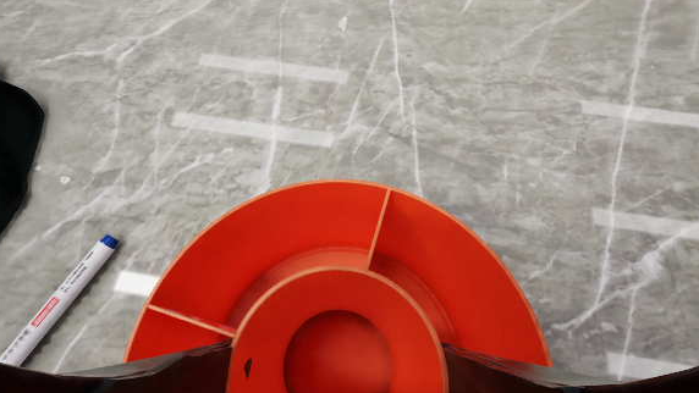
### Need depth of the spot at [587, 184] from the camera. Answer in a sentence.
The depth is 25.7 cm.

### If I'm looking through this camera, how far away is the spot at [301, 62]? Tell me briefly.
Close to 29.6 cm.

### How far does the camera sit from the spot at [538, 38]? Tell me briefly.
31.1 cm or so.

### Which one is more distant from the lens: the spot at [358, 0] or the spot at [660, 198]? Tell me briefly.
Looks like the spot at [358, 0].

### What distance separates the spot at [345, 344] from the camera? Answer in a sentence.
The camera is 18.9 cm from the spot at [345, 344].

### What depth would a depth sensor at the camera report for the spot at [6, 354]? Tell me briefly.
About 19.4 cm from the camera.

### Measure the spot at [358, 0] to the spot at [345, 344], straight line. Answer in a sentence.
They're about 29.4 cm apart.

